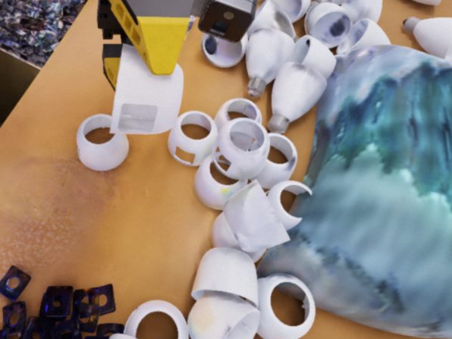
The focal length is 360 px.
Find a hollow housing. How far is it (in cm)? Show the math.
Position in the image: (139, 87)
Edges: (116, 88), (181, 98)
Size in the image = sqrt((181 - 116)**2 + (98 - 88)**2) = 66 px
Physical size ~ 4.7 cm
Depth = focal length * physical size / size in the image = 360 * 4.7 / 66 = 25.6 cm
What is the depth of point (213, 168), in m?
0.48
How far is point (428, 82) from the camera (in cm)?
42.7
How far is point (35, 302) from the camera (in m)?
0.38
